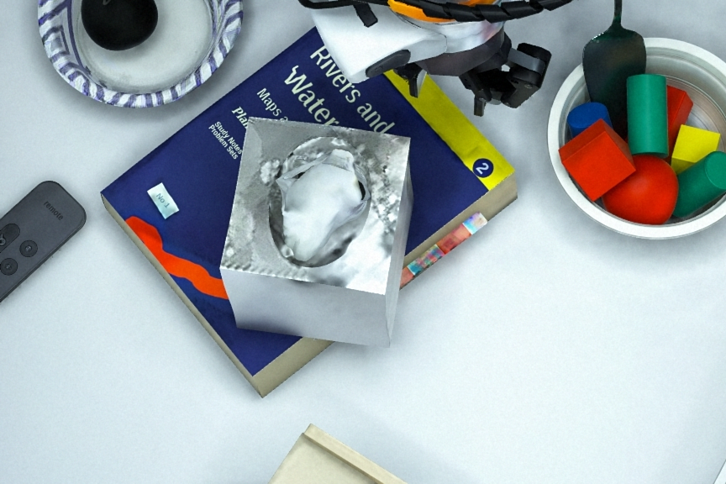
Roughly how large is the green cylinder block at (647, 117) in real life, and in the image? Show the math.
Real span ≈ 5.9 cm
Opposite edges: (646, 74), (648, 154)
Span in pixels = √((648 − 646)² + (154 − 74)²) = 80 px
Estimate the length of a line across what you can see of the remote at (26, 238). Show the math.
Real span ≈ 4.8 cm
Opposite edges: (5, 214), (46, 260)
Span in pixels = √((46 − 5)² + (260 − 214)²) = 62 px
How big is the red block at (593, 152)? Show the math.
Real span ≈ 4.5 cm
Opposite edges: (579, 133), (616, 184)
Span in pixels = √((616 − 579)² + (184 − 133)²) = 63 px
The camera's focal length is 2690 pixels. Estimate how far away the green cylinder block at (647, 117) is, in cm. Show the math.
Distance from the camera = focal length × real span ÷ span in pixels = 2690 × 5.9 ÷ 80 = 198.4 cm
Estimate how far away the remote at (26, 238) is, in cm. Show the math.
Distance from the camera = focal length × real span ÷ span in pixels = 2690 × 4.8 ÷ 62 = 208.3 cm
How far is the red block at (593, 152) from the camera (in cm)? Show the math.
Distance from the camera = focal length × real span ÷ span in pixels = 2690 × 4.5 ÷ 63 = 192.1 cm
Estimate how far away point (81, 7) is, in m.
1.986
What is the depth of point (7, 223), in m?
1.975
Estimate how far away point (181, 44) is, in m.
2.024
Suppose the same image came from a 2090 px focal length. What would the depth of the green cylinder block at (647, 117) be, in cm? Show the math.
Distance from the camera = focal length × real span ÷ span in pixels = 2090 × 5.9 ÷ 80 = 154.1 cm
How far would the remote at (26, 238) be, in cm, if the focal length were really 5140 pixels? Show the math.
Distance from the camera = focal length × real span ÷ span in pixels = 5140 × 4.8 ÷ 62 = 397.9 cm
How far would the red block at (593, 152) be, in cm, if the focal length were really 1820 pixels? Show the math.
Distance from the camera = focal length × real span ÷ span in pixels = 1820 × 4.5 ÷ 63 = 130.0 cm
